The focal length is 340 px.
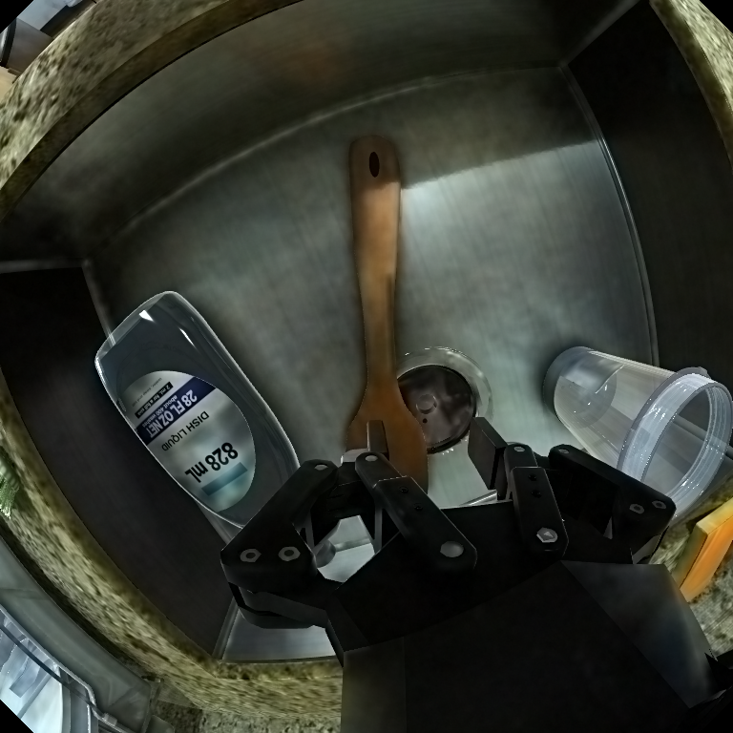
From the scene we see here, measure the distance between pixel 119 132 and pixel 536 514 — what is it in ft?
0.859

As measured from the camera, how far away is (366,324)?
0.263 meters

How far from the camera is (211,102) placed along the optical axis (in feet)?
0.492

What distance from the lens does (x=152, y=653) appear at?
0.193 metres

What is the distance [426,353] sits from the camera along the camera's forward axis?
28.3cm

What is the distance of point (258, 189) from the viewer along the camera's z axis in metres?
0.241

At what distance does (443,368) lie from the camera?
0.298 metres

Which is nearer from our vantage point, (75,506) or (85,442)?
(75,506)

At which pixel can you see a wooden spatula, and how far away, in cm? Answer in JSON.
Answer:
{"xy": [367, 195], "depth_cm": 23.6}

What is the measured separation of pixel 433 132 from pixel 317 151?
0.096 meters

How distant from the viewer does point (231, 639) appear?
237 millimetres

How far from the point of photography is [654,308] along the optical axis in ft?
0.837

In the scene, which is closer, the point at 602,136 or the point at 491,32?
the point at 491,32

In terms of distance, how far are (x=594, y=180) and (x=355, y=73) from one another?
0.747 feet

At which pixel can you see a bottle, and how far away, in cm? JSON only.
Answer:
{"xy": [220, 440], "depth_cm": 24.0}

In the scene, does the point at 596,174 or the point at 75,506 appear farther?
the point at 596,174

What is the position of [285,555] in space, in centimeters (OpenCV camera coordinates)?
(-2.0, 4.6, 7.2)

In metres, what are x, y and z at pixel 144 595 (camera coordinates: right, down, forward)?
(-0.179, 0.184, 0.190)

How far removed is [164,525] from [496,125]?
46.2 centimetres
